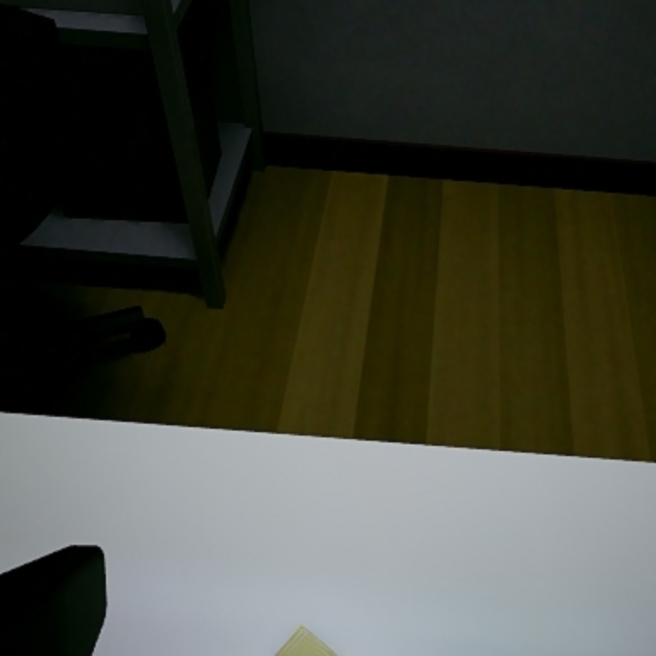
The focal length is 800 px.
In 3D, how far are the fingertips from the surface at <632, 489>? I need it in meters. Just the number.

0.328

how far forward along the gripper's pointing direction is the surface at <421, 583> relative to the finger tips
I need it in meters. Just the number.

0.244

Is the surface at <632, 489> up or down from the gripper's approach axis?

down

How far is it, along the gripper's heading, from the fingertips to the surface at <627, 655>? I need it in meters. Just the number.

0.220

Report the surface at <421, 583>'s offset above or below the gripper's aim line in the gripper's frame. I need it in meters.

down 0.135

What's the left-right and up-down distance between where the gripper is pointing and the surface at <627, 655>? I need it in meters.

right 0.101, down 0.157

